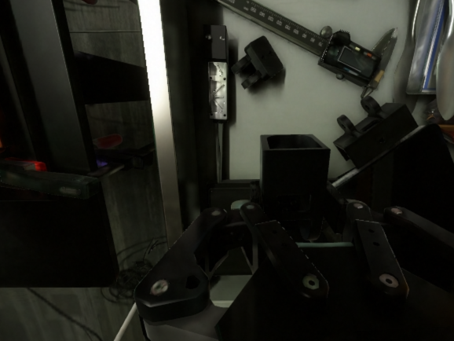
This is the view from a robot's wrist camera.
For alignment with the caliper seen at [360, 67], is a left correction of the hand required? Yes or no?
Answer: No.
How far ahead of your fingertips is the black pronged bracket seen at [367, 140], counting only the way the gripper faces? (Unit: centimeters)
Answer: 8.0 cm.
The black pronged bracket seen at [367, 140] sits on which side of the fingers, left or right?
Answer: Right.
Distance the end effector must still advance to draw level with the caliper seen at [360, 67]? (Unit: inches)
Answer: 4.0 in.
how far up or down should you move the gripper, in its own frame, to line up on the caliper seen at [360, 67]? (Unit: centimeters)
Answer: Up 9.5 cm.
